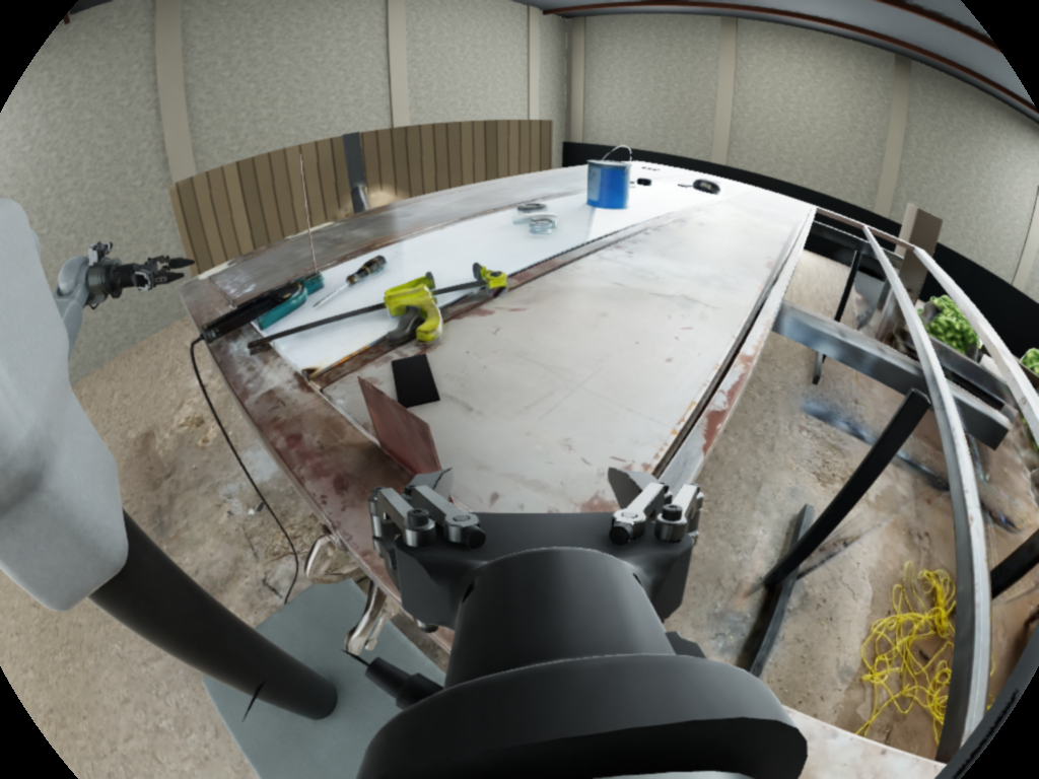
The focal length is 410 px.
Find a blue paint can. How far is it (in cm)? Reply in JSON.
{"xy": [601, 190], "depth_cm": 128.2}
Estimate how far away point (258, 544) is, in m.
1.31
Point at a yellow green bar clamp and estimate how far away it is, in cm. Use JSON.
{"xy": [409, 299], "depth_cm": 65.6}
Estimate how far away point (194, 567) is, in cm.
117.4
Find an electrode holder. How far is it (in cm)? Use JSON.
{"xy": [281, 301], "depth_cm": 68.8}
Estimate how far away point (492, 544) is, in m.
0.11
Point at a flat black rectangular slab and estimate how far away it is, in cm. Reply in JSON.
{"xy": [418, 380], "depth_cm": 51.8}
